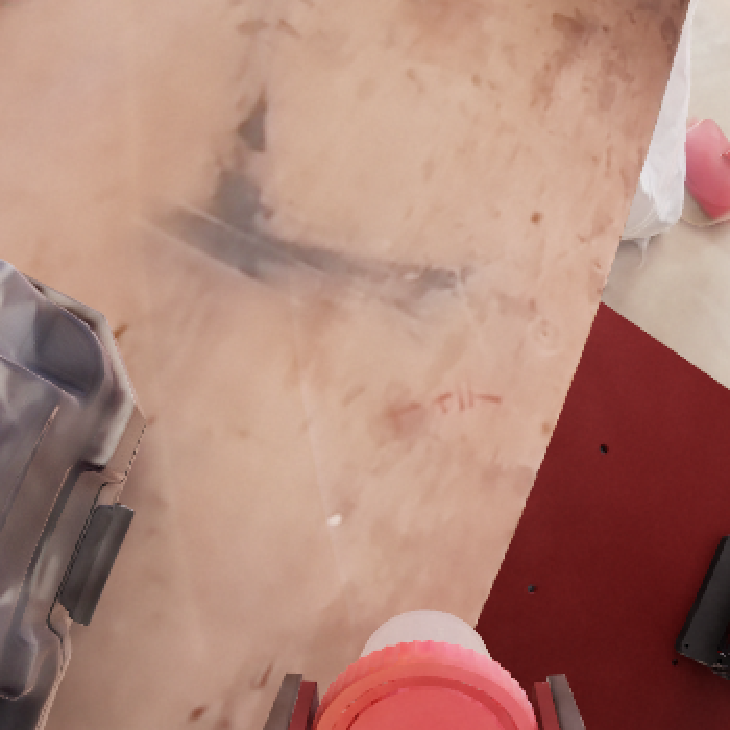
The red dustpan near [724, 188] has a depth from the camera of 50.5 in.
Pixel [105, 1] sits 14.2 in from the camera.
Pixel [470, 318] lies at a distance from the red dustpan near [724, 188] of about 45.8 in.
